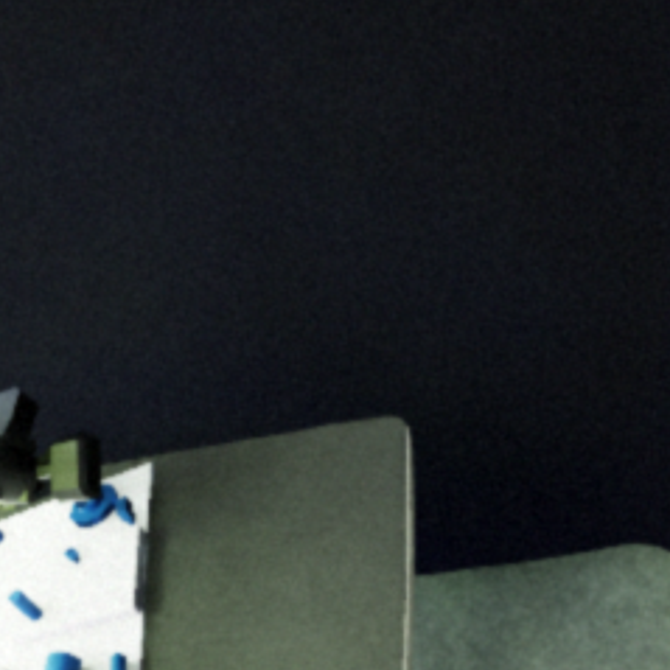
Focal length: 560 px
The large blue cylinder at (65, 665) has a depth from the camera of 36.2 centimeters.
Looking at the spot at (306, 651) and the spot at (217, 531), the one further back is the spot at (217, 531).
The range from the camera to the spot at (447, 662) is 110.8 centimeters.
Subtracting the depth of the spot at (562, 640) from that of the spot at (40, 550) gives -54.4 centimeters.
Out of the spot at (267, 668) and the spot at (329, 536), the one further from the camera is the spot at (329, 536).
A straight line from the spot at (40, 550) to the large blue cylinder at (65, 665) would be 20.7 centimeters long.
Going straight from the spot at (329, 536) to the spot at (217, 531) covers 11.7 centimeters.
